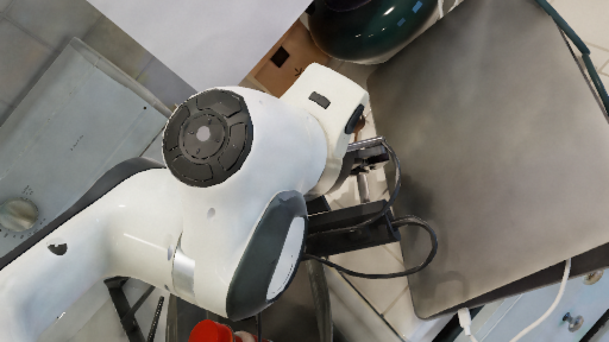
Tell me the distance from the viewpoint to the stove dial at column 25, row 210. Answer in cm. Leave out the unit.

83.5

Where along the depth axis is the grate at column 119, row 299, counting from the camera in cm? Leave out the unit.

91.5

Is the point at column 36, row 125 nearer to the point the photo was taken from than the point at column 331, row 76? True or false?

False

